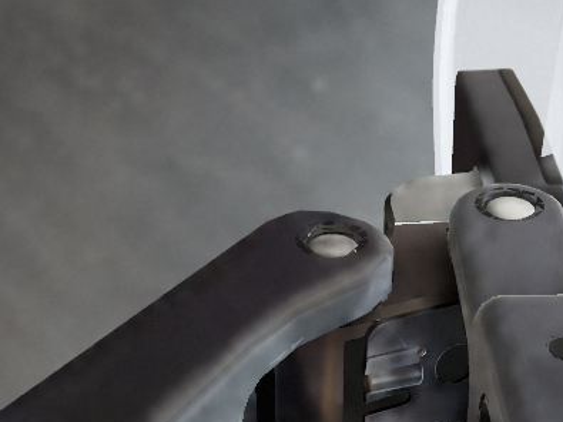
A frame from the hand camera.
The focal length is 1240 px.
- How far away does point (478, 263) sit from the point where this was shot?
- 11.2 centimetres
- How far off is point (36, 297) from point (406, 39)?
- 8.5 centimetres
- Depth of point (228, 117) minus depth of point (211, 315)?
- 11.7 centimetres
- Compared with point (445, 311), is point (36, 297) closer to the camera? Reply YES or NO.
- NO
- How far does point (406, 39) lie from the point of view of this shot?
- 23.7 centimetres
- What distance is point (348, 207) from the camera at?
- 24.7 centimetres
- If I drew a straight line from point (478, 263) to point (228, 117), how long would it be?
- 11.6 centimetres
